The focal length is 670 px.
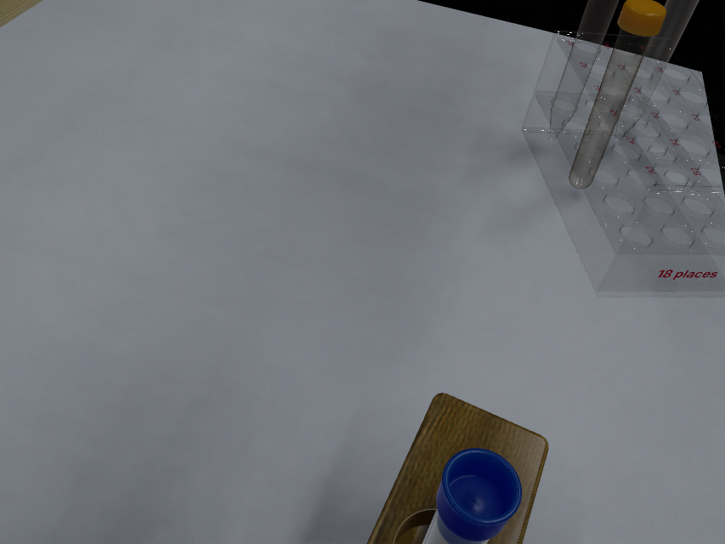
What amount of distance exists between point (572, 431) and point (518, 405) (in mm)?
25

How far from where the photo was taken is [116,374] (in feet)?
0.934

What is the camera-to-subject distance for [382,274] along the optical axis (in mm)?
343

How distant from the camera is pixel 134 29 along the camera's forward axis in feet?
1.578

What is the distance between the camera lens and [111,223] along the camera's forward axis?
345 mm

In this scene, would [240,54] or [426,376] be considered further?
[240,54]

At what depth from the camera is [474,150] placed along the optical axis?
0.430 metres

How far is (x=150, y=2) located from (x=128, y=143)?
179 mm

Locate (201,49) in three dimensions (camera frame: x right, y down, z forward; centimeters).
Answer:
(-11.3, -15.6, 47.3)

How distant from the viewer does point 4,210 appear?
343 millimetres

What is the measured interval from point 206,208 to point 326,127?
106 millimetres

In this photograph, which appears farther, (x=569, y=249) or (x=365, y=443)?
(x=569, y=249)

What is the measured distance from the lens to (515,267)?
0.359 meters

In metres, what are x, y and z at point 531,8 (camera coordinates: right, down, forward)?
(0.337, -0.523, 1.321)

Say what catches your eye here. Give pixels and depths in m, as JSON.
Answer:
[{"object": "orange capped test tube", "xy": [629, 54], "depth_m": 0.338}, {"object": "clear plastic tube rack", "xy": [643, 252], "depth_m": 0.326}]

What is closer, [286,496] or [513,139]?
[286,496]

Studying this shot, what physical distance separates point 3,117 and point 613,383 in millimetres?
365

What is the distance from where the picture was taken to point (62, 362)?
286 mm
